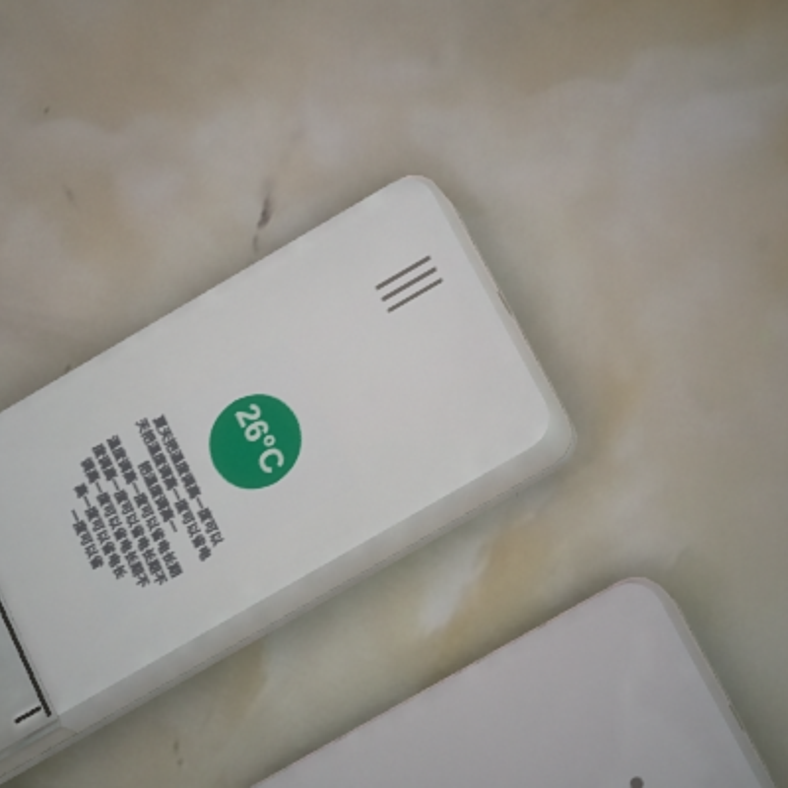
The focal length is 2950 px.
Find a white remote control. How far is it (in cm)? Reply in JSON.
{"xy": [414, 389], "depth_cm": 46.9}
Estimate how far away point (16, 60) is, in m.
0.53
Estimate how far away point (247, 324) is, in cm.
48.0
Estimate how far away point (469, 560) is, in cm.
47.8
